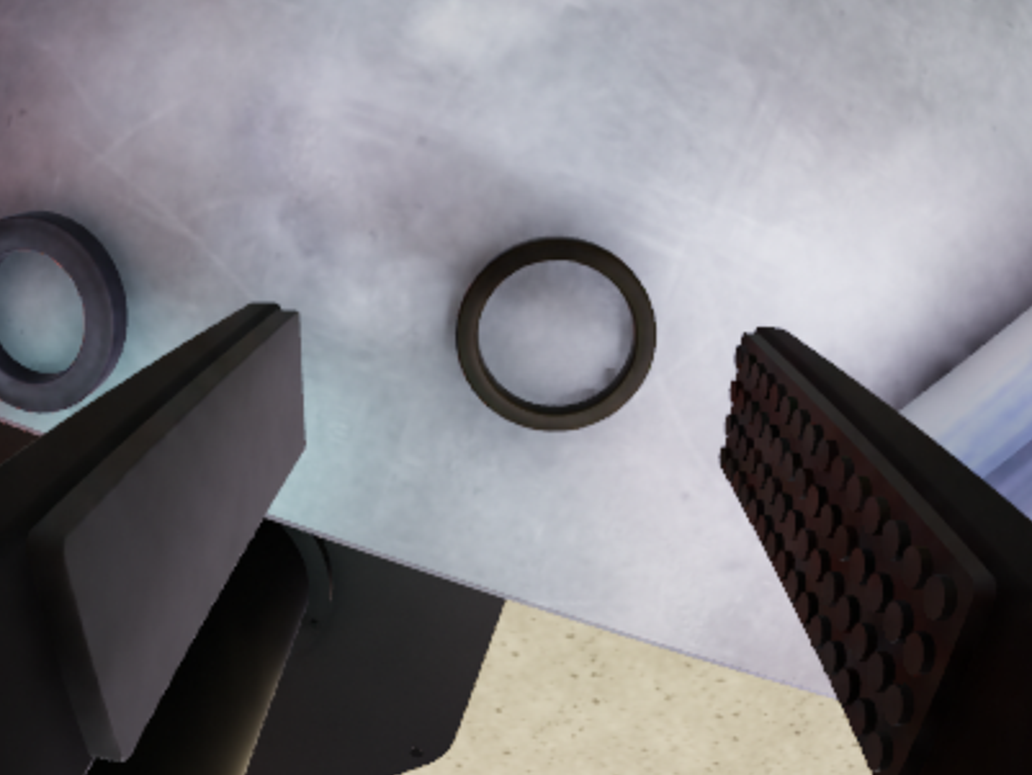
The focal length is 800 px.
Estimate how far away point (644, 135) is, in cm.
12.5
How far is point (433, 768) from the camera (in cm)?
127.6
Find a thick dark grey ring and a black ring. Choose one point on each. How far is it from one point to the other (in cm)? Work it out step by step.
Thick dark grey ring: pixel (109, 343), depth ≈ 13.8 cm
Black ring: pixel (606, 400), depth ≈ 14.3 cm
Offset across the image ≈ 9.4 cm
Depth offset = 14.3 − 13.8 = 0.5 cm
Straight-line distance = √(offset across the image² + depth offset²) = √(9.4² + 0.5²) = 9.4 cm
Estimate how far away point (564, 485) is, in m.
0.156
